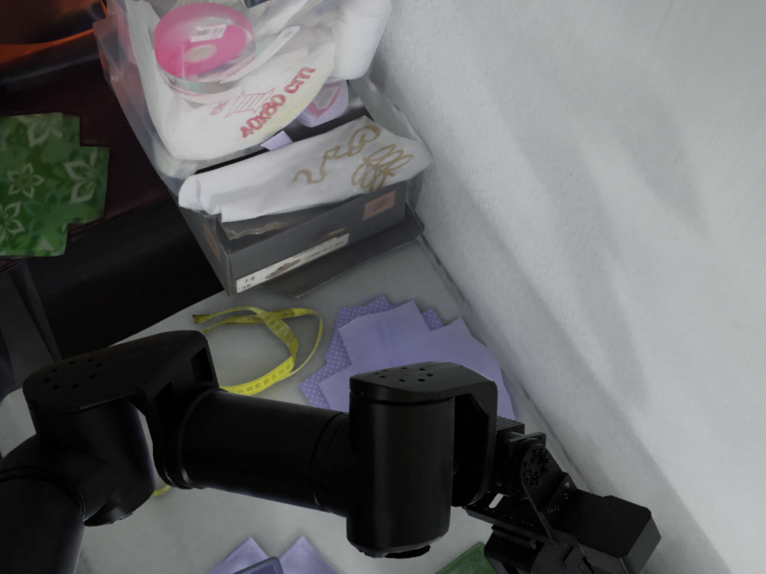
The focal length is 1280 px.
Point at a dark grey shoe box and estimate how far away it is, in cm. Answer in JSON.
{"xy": [314, 255], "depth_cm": 149.1}
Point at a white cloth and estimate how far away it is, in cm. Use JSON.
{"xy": [364, 166], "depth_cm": 142.5}
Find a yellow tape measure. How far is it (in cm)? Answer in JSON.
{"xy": [275, 325], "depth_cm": 146.0}
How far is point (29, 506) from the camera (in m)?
0.892
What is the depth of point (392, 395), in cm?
89.0
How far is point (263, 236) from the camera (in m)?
1.384
